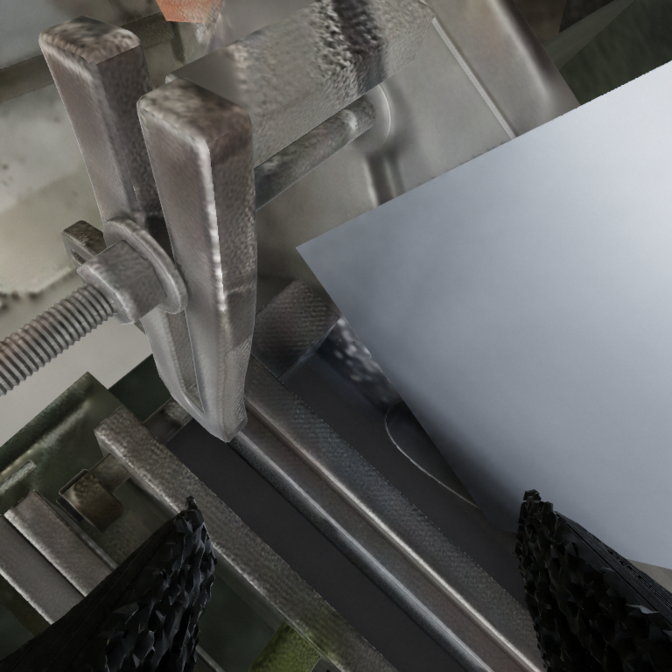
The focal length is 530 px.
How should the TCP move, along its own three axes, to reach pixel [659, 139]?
About 122 mm to the right, 53 mm up and 149 mm forward.
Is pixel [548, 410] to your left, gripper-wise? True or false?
False
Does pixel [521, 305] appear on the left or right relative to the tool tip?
From what I can see, right.
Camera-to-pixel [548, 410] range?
352 mm or so.
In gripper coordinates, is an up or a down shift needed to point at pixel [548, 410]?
For pointing at pixel [548, 410], the required vertical shift in the gripper's own frame is down.
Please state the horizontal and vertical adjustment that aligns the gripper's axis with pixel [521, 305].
To center pixel [521, 305] on the tool axis, the gripper moves 102 mm to the right and 45 mm down.
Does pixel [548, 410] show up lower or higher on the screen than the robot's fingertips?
In the 2D image, pixel [548, 410] appears higher than the robot's fingertips.
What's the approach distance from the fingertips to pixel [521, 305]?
Looks like 210 mm.
